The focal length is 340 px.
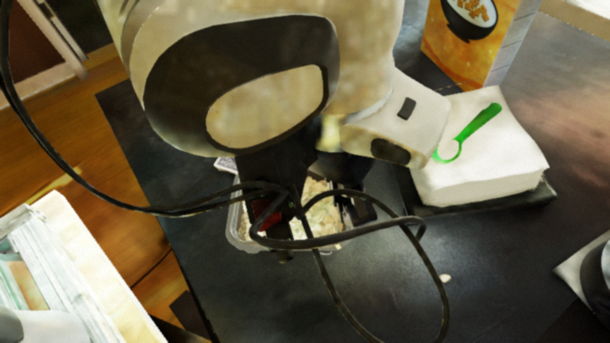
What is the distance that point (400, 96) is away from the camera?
0.871 ft

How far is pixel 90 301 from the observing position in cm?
44.1

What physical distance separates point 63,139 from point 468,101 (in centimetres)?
193.1

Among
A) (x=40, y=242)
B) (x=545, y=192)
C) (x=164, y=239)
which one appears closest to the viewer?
(x=40, y=242)

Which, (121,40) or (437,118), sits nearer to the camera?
(121,40)

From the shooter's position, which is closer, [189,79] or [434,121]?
[189,79]

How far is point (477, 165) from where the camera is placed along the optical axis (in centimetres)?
49.2

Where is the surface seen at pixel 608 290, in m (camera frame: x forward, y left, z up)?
(0.416, -0.369, -0.145)

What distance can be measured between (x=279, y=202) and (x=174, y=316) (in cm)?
117.1

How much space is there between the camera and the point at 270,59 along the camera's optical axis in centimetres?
16.2

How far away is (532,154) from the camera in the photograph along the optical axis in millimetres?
483

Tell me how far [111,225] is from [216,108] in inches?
59.55

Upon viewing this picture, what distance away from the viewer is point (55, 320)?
37.9cm

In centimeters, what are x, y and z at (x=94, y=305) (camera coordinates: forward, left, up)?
(44.9, 27.7, -17.6)

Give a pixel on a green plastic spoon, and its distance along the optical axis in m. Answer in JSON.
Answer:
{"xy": [484, 116], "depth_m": 0.529}

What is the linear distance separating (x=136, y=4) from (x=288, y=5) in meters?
0.082

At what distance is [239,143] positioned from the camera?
19.2 cm

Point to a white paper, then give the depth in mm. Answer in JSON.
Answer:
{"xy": [572, 265], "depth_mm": 479}

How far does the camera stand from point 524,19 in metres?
0.539
